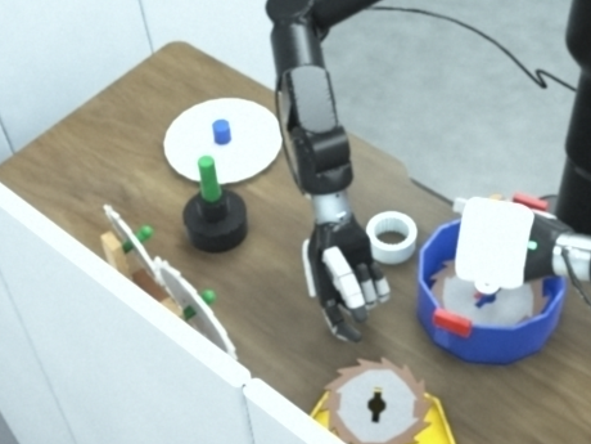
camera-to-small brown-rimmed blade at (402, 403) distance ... 1.1 meters.
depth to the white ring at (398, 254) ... 1.4 meters.
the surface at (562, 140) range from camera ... 2.6 meters.
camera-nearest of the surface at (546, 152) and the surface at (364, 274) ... The surface at (364, 274).
